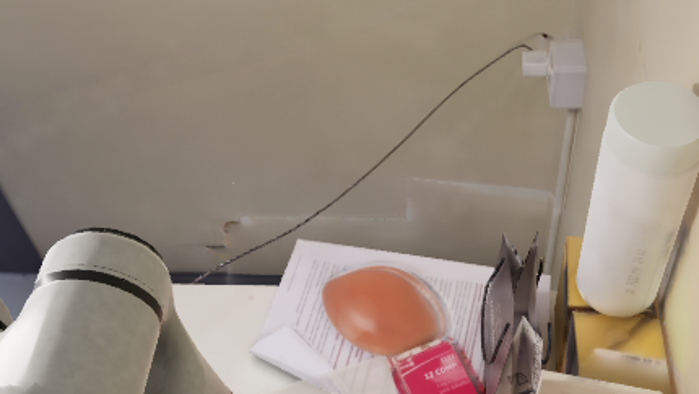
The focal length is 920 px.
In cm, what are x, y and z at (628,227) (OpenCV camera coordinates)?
(21.8, 2.4, 70.8)

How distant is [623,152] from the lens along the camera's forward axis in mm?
658

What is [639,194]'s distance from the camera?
67.5cm

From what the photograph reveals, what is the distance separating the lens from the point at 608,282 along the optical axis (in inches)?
30.33

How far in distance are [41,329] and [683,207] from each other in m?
0.504

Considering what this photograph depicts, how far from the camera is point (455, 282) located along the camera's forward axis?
39.28 inches

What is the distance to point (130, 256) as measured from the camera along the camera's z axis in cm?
40.1

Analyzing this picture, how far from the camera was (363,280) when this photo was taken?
3.187ft

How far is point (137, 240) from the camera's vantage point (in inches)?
16.25

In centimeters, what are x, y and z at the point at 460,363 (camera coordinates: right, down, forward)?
(11.2, 16.8, 91.7)

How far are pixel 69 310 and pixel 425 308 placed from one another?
1.994 feet

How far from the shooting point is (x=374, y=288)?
3.146ft

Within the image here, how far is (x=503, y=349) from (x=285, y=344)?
0.781 feet

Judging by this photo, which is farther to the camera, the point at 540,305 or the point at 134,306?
the point at 540,305

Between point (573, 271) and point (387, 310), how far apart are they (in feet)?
0.657

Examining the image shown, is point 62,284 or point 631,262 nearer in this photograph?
point 62,284

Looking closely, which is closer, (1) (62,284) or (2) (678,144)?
(1) (62,284)
